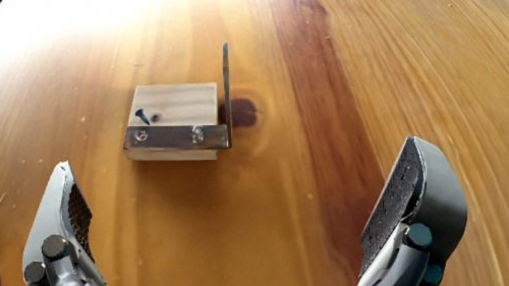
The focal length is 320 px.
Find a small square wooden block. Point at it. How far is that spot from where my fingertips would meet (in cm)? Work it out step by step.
Where the fingertips would meet: at (232, 146), depth ~ 13.1 cm
Small square wooden block: at (164, 110), depth ~ 19.2 cm
Forward = object depth - fingertip depth = 19.2 - 13.1 = 6.1 cm
Right of the fingertips ~ -3.9 cm
Down from the fingertips ~ -1.2 cm
Straight-line distance = sqrt(forward**2 + right**2 + down**2) = sqrt(6.1**2 + (-3.9)**2 + (-1.2)**2) = 7.3 cm
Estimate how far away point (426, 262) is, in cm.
6.0
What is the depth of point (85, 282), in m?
0.064
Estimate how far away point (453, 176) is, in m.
0.074
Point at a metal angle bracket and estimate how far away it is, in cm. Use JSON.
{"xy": [170, 134], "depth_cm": 17.8}
